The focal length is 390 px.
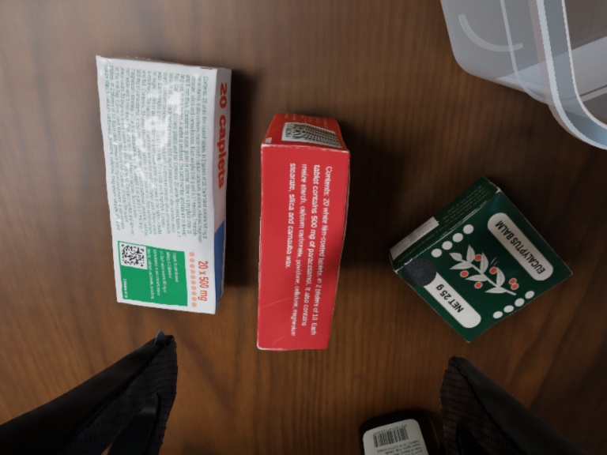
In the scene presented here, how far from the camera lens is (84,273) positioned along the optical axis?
0.231 meters

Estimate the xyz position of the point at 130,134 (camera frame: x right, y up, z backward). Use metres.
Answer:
(-0.074, 0.040, -0.168)

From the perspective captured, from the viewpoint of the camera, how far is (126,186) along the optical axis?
0.582 feet

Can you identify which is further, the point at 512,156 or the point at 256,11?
the point at 512,156

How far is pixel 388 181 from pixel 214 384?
0.578 feet

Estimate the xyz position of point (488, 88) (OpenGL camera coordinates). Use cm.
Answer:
(8.6, 6.5, -18.2)

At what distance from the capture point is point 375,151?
7.70 inches

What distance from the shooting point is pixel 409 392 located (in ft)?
0.850

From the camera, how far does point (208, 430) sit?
281 mm

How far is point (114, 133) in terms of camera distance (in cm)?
17.0

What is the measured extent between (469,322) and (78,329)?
23.4 cm

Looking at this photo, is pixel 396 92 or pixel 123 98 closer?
pixel 123 98

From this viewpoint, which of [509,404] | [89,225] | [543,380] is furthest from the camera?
[543,380]

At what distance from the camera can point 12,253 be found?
22.7 centimetres

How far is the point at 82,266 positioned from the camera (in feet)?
0.752

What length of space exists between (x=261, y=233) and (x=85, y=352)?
0.622ft

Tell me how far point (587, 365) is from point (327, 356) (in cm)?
16.2
